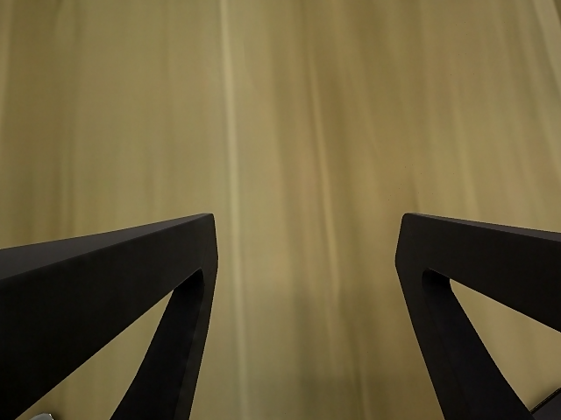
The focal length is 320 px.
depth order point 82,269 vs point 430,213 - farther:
point 430,213
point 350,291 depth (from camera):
0.150 metres
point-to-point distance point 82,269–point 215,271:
0.049 metres
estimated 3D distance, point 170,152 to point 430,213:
0.137 metres
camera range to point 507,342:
0.138 metres
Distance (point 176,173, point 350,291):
0.107 metres
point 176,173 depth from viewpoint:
0.173 metres
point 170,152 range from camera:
0.176 metres
